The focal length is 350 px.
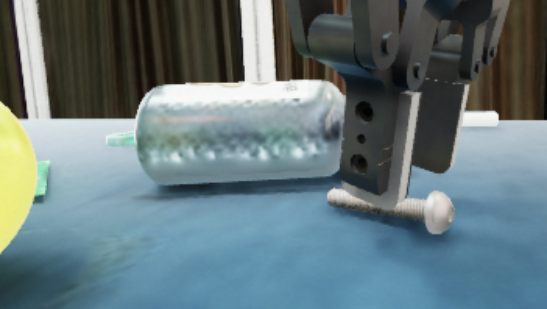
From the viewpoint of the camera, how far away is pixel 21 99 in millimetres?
914

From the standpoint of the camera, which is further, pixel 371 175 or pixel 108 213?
pixel 108 213

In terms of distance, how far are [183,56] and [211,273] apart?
0.68m

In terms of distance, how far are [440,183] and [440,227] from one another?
6.6 centimetres

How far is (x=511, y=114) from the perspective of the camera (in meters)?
0.54

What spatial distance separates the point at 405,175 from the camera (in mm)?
102

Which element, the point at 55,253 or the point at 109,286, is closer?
the point at 109,286

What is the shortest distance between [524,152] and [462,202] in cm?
11.8

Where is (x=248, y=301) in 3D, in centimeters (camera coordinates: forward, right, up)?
(9.9, -0.4, -3.8)

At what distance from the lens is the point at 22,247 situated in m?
0.15

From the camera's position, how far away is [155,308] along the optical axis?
104 mm

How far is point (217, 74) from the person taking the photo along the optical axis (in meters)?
0.71

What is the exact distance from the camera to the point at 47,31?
34.19 inches

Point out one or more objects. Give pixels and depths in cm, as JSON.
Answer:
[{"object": "bottle", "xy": [293, 142], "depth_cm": 18.0}]

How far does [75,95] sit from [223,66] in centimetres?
36.8

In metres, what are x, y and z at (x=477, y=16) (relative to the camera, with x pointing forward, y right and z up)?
(0.106, 0.072, 0.049)

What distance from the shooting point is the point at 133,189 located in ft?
0.70

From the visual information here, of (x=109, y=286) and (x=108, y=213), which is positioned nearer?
(x=109, y=286)
